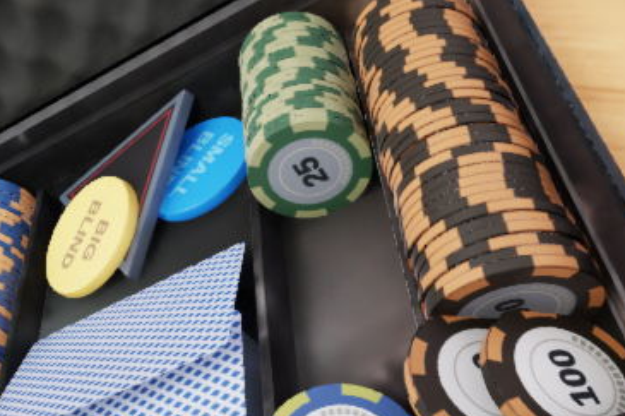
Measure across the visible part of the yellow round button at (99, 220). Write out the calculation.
Real size ≈ 4.8 cm
Edges: (63, 294), (121, 178)
Size in pixels = sqrt((121 - 63)^2 + (294 - 178)^2) = 130 px
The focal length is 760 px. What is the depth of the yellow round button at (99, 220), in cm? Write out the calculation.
Depth = focal length * real size / size in pixels = 760 * 4.8 / 130 = 28.1 cm
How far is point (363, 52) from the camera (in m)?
0.234
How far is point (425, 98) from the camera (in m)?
0.197
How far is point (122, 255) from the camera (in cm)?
27.0
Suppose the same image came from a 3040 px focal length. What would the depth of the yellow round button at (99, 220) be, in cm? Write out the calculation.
Depth = focal length * real size / size in pixels = 3040 * 4.8 / 130 = 112.2 cm
